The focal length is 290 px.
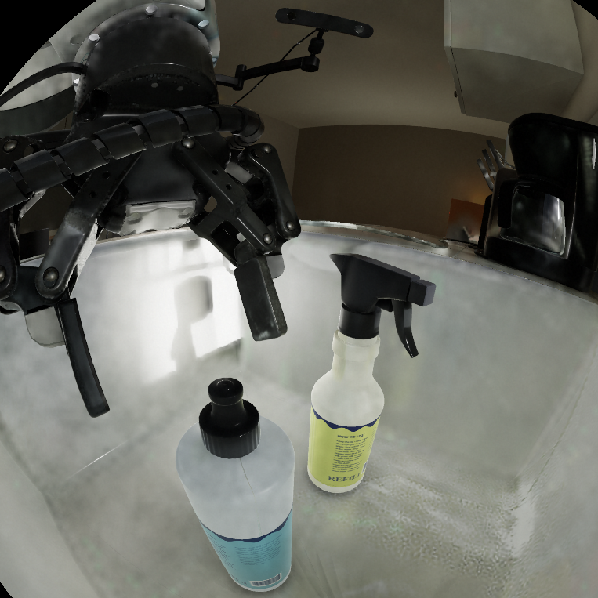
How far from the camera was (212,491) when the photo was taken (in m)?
0.095

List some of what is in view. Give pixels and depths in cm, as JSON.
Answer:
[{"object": "blue soap bottle", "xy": [262, 520], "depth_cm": 10.3}, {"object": "black coffee maker", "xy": [583, 183], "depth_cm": 22.4}, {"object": "spray bottle", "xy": [345, 462], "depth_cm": 23.4}]

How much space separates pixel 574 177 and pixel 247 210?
1.727 feet

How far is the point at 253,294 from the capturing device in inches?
5.28

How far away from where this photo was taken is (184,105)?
106 mm

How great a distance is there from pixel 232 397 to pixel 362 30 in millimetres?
599

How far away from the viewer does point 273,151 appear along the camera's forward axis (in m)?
0.145

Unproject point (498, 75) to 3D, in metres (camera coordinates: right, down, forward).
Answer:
(0.481, -0.620, 0.456)

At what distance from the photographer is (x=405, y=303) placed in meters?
0.179

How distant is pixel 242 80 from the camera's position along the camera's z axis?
1.715 feet

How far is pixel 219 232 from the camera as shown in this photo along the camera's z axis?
14.0cm

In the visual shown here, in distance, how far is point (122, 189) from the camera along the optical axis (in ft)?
0.297

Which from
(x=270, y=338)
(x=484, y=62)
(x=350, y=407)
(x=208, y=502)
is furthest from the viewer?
(x=484, y=62)

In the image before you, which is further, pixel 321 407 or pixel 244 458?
pixel 321 407

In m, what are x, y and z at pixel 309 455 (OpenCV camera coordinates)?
(0.008, 0.162, 0.264)

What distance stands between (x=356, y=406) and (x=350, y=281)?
0.101m

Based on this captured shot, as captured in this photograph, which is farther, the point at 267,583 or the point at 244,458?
the point at 267,583

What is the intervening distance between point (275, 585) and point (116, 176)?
0.285m
